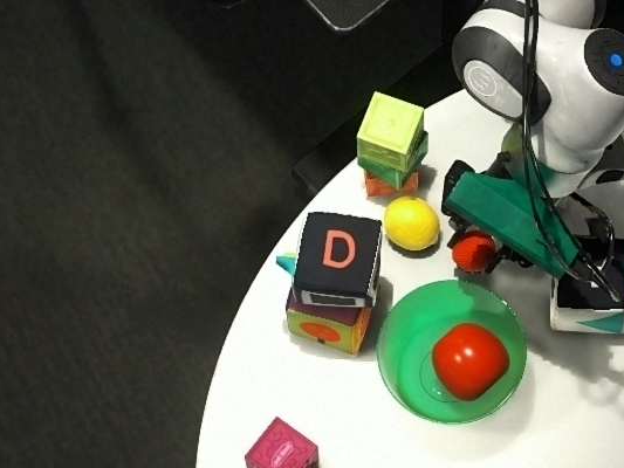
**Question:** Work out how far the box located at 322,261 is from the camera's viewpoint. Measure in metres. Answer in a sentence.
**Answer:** It's about 2.70 m away.

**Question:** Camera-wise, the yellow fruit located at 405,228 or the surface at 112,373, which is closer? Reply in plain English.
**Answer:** The yellow fruit located at 405,228, by the look of it.

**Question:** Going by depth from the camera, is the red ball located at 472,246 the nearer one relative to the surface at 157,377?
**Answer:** yes

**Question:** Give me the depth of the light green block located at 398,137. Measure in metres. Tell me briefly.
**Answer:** Around 2.75 m.

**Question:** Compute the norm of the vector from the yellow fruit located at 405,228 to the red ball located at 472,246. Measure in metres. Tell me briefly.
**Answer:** 0.09 m or so.

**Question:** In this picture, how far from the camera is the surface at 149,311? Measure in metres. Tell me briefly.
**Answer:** Maybe 3.64 m.

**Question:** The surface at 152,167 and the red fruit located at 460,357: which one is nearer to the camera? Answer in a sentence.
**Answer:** It looks like the red fruit located at 460,357 is nearer.

